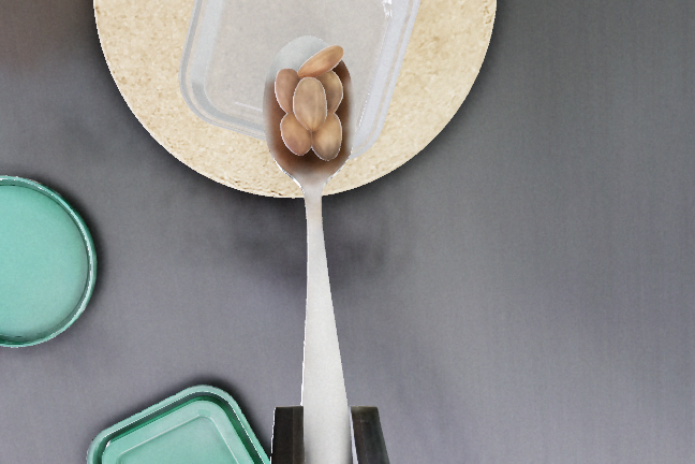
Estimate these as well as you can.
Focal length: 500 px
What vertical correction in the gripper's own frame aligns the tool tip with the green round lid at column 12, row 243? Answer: The gripper should go 0.014 meters down.
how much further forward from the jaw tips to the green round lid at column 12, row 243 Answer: 0.133 meters.
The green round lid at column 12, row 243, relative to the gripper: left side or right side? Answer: Pretty sure it's left.
